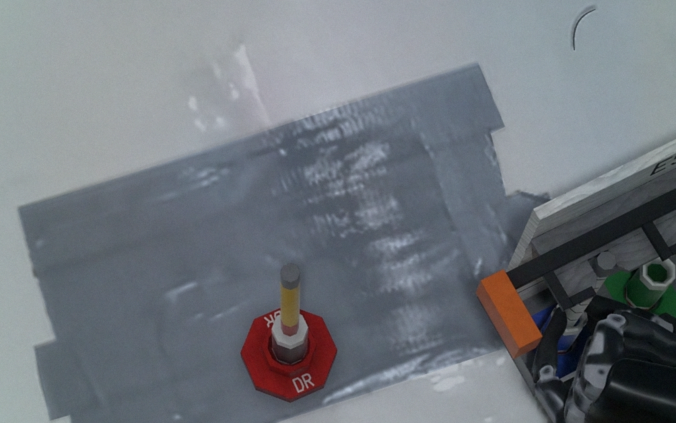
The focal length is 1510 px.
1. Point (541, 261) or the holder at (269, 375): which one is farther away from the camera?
holder at (269, 375)
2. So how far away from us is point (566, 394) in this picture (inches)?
33.3
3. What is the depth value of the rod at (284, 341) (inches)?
34.9
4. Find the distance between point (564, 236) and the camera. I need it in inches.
31.9
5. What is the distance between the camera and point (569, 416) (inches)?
32.4
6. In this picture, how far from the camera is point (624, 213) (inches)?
32.1
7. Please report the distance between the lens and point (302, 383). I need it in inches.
36.8
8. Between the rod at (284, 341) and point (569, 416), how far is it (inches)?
6.9
